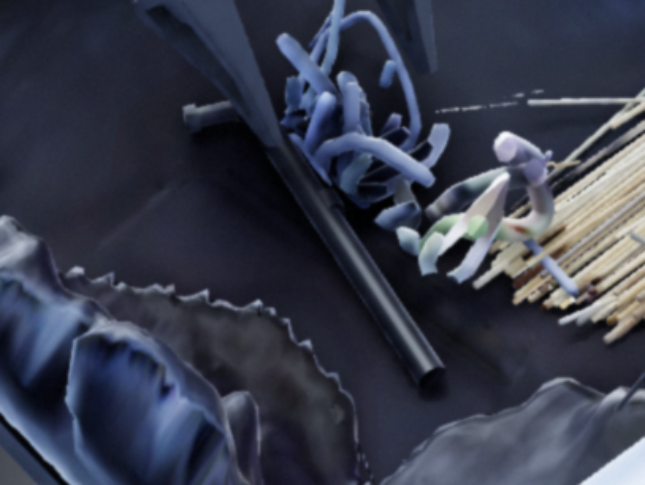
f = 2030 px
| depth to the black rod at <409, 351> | 0.797 m |
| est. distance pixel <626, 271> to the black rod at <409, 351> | 0.097 m |
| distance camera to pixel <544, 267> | 0.823 m |
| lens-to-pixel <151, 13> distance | 0.810 m |
